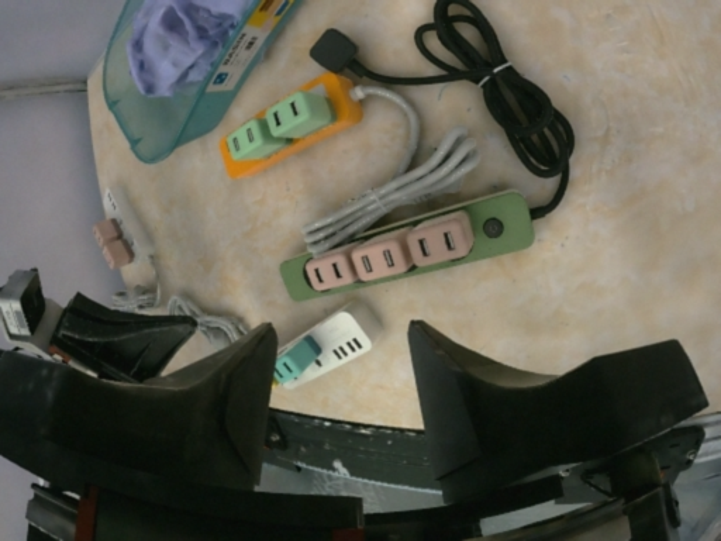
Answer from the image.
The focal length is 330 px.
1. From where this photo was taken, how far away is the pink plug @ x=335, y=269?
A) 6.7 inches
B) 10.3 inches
B
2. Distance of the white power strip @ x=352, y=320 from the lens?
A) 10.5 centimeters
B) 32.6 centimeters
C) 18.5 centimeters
B
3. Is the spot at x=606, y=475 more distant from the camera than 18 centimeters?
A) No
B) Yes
B
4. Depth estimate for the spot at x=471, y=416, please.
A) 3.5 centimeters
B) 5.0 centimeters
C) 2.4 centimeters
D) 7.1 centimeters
D
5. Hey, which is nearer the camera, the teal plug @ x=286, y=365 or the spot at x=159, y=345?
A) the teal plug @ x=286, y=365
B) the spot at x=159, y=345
B
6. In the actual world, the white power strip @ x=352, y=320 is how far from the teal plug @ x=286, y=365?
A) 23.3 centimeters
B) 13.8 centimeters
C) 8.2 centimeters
C
